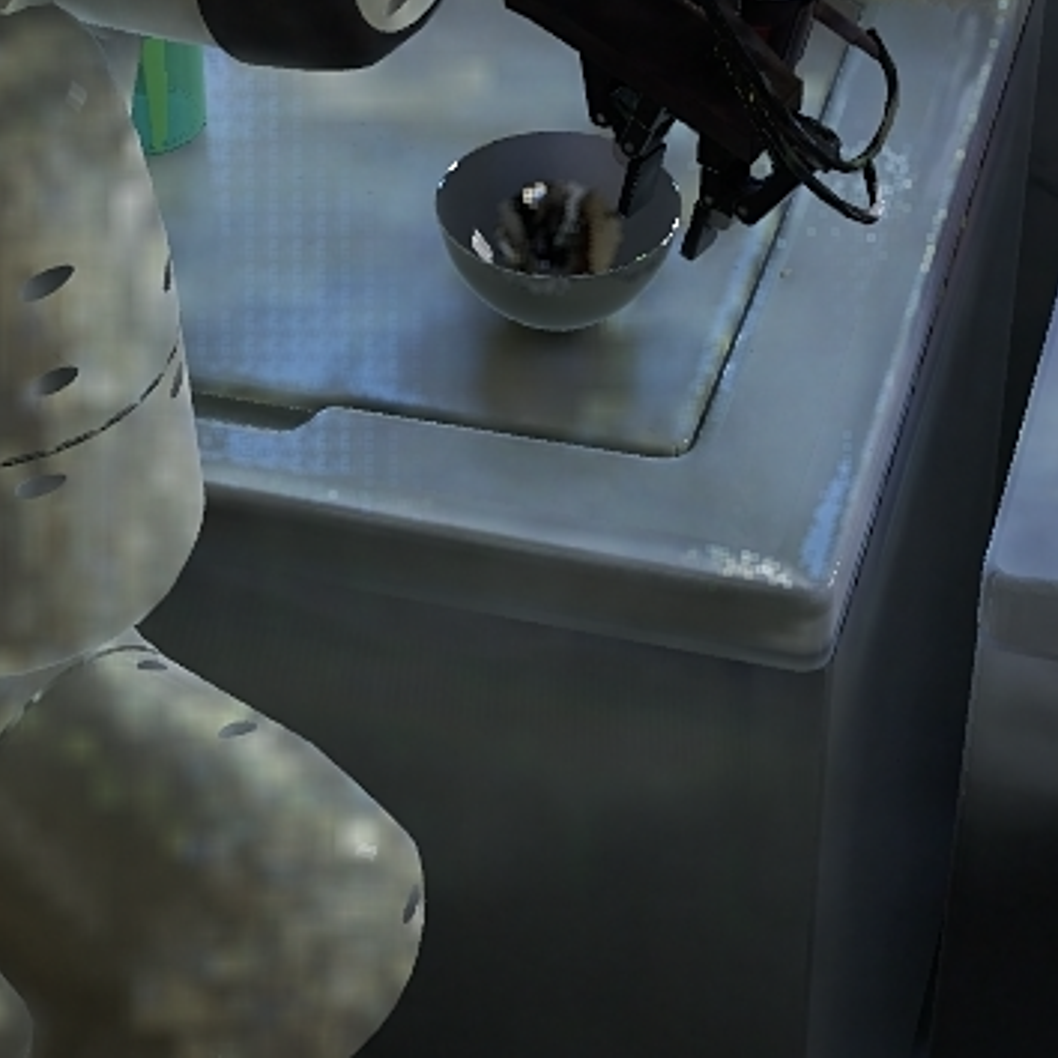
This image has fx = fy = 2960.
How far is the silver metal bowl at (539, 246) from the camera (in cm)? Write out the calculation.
Real size ≈ 11.8 cm
Opposite edges: (440, 230), (678, 230)
Size in pixels = 678 - 440 = 238 px
Distance from the camera = focal length · real size / size in pixels = 2960 · 11.8 / 238 = 146.8 cm
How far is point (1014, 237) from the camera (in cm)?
194.7
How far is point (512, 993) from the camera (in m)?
1.546
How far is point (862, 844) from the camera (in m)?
1.622
